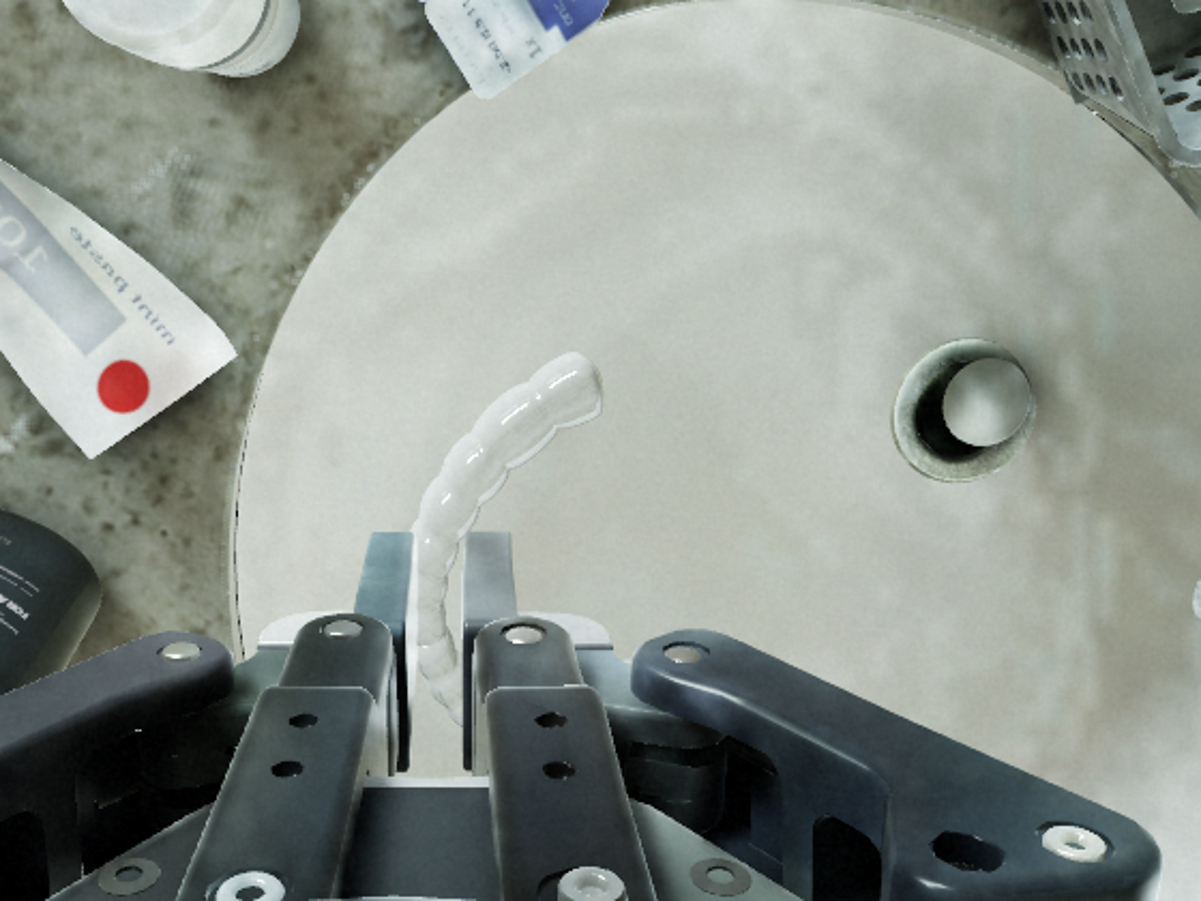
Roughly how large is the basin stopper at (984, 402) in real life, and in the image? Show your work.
True size ≈ 3.6 cm
Opposite edges: (954, 433), (1018, 369)
Size in pixels = √((1018 − 954)² + (433 − 369)²) = 91 px
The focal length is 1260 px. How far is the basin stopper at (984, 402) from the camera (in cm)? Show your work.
Depth = focal length × true size / size in pixels = 1260 × 3.6 / 91 = 49.8 cm
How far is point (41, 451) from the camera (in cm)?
36.3
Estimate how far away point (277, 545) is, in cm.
42.6
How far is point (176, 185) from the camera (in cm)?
34.6
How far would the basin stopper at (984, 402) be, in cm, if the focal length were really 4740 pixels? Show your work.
Depth = focal length × true size / size in pixels = 4740 × 3.6 / 91 = 187.5 cm
